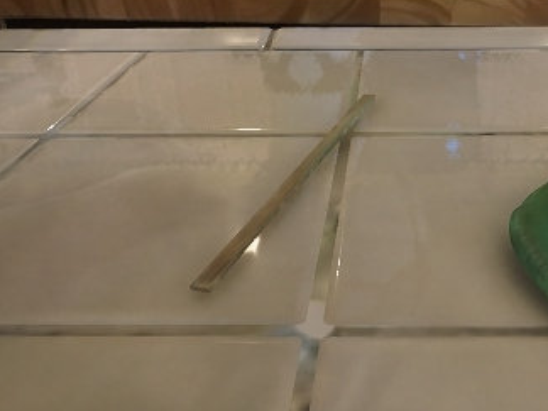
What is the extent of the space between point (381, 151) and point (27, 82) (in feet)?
0.593

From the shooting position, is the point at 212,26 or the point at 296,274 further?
the point at 212,26

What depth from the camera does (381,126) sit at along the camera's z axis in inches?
10.13

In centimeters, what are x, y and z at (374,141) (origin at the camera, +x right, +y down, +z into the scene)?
(3.7, -2.3, 24.5)

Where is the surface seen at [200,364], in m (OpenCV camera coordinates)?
(-0.014, 0.033, 0.151)

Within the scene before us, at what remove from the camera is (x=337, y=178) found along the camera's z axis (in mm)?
223

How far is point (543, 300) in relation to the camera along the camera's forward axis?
6.14 inches

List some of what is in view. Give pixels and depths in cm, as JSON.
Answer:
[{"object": "wooden skewer", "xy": [224, 268], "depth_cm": 17.8}]

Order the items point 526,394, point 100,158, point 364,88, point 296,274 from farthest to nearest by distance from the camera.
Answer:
point 364,88
point 100,158
point 296,274
point 526,394

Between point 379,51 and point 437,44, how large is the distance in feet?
0.100

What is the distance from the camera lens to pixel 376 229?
0.192 metres

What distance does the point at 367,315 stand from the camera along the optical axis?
0.159 metres

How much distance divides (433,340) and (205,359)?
0.160 feet

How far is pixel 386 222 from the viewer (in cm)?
19.5

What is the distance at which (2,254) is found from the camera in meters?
0.200

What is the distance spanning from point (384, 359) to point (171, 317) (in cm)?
5.1

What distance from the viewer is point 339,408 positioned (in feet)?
0.443

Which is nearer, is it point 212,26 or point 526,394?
point 526,394
